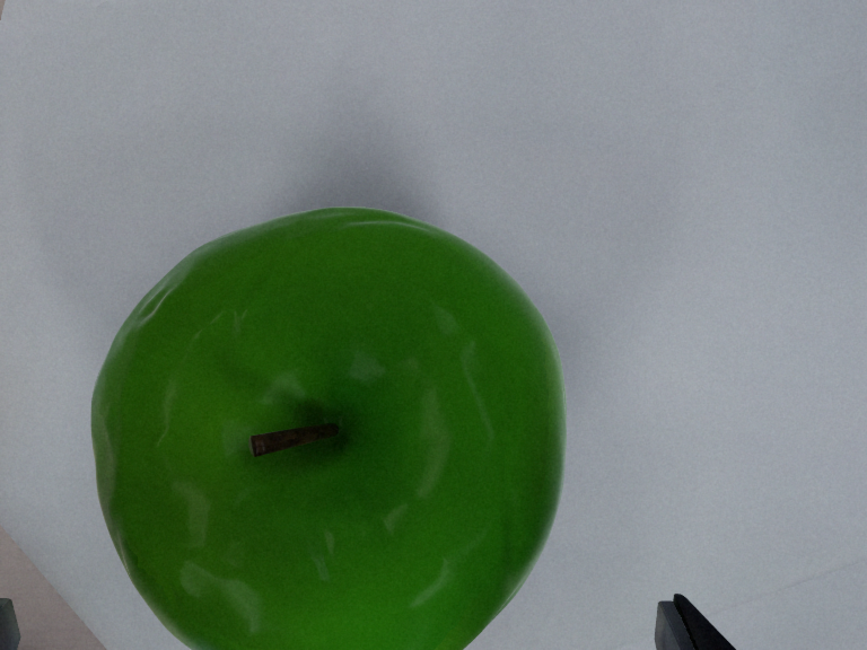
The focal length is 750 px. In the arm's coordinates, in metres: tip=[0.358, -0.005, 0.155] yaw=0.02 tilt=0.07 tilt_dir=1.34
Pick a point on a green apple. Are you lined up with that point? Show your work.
Green apple: at (263, 427)
Where the gripper would land: (353, 386)
Gap right in the picture ≈ -0.009 m
Gap up in the picture ≈ 0.025 m (as if seen from straight overhead; perspective puts the point's pixel below the landing spot)
Picture right, in the arm's axes = (cos(yaw), sin(yaw)) = (cos(0.02), sin(0.02)) = (1.000, 0.020)
Picture up, in the arm's axes = (-sin(yaw), cos(yaw)) = (-0.020, 1.000)
Move = gap right × picture right + gap up × picture up = -0.009 × (1.000, 0.020) + 0.025 × (-0.020, 1.000) = (-0.009, 0.025) m
Goal = tip + move = (0.358, -0.005) + (-0.009, 0.025) = (0.349, 0.020) m
Length of the move = √((-0.009)² + 0.025²) = 0.027 m
Lined up (within 0.02 m)? 0.027 ≥ 0.02, so no
